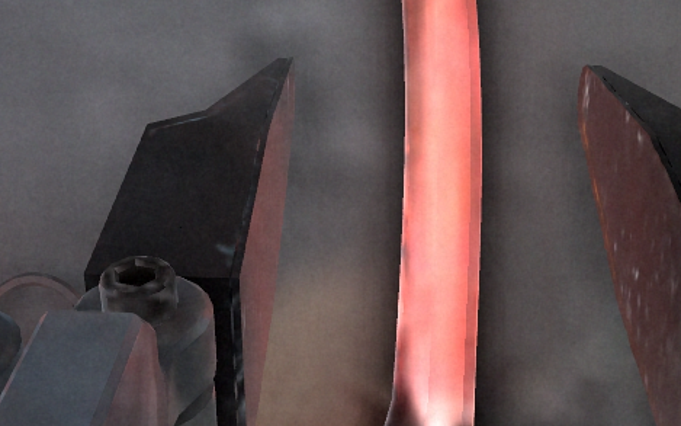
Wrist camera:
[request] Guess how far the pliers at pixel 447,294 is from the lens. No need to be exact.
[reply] 14 cm
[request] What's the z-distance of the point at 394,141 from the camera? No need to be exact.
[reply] 16 cm
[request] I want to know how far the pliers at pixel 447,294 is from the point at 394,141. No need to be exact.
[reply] 3 cm
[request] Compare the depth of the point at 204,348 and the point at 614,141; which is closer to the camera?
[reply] the point at 204,348
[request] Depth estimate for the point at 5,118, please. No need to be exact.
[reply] 16 cm
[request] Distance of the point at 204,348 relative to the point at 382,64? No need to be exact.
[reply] 9 cm
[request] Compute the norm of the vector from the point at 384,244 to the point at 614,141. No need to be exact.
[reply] 5 cm
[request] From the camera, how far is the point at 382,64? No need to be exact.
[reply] 16 cm
